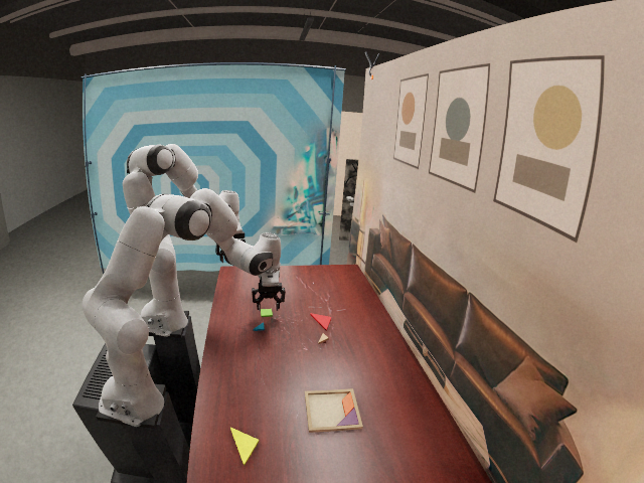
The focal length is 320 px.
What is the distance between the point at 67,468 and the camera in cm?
100.0

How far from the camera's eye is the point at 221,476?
0.645 metres

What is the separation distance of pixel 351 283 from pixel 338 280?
0.239 ft

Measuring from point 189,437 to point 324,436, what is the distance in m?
0.913

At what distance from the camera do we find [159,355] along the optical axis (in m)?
1.188

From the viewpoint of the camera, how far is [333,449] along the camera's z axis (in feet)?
2.511

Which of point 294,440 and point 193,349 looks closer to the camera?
point 294,440

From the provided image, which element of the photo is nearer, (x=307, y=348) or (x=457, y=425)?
(x=457, y=425)

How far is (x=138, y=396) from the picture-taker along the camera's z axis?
73.2cm

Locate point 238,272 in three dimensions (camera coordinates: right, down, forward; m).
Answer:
(-0.451, 0.167, 1.707)

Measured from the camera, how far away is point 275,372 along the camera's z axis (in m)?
1.040

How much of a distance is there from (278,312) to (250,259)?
1.266 ft

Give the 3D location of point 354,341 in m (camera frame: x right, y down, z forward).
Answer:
(0.130, 0.398, 1.233)

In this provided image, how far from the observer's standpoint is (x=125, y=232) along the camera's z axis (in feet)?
2.214

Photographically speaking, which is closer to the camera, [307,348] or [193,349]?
[307,348]

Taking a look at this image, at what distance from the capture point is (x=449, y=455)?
0.733 m

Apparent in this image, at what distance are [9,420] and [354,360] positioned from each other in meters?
2.155
